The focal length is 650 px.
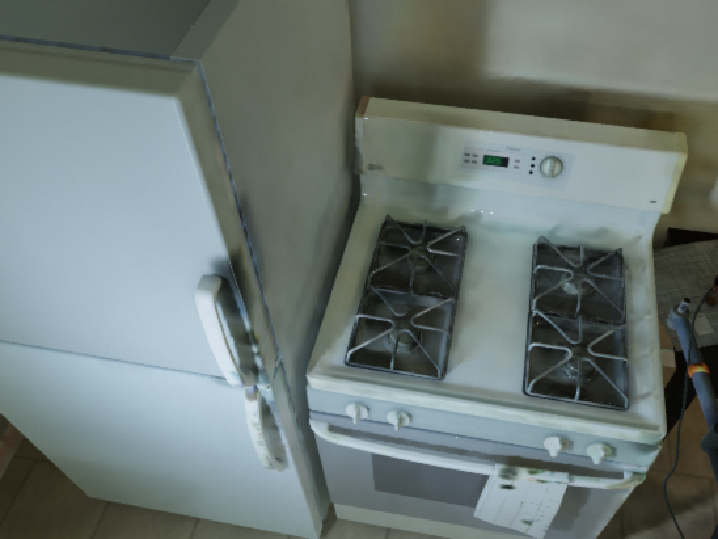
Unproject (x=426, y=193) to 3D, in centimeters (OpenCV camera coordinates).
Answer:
(17.7, -19.8, 168.2)

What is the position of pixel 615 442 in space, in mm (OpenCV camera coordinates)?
(533, 360, 1306)

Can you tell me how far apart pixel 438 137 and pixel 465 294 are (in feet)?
1.237

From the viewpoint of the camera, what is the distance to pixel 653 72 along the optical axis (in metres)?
1.506

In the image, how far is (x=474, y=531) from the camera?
190.6cm

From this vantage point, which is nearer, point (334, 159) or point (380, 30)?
point (334, 159)

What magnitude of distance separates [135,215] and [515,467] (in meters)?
0.939

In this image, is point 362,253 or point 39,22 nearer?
point 39,22

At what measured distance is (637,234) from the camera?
1.598 m

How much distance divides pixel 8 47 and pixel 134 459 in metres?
1.228

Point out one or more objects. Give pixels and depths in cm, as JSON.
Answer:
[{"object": "freezer door", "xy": [7, 215], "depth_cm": 100.2}, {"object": "fridge door", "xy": [208, 422], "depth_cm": 146.2}, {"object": "towel", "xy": [529, 508], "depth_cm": 150.0}]

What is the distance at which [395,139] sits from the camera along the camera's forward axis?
154.3 centimetres

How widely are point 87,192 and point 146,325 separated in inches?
13.01

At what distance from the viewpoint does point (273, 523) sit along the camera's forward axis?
1976mm

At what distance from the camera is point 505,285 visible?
154.1 cm

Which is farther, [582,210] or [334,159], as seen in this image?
[582,210]

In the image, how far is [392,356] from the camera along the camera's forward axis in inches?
54.78

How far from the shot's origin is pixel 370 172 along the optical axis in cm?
160.5
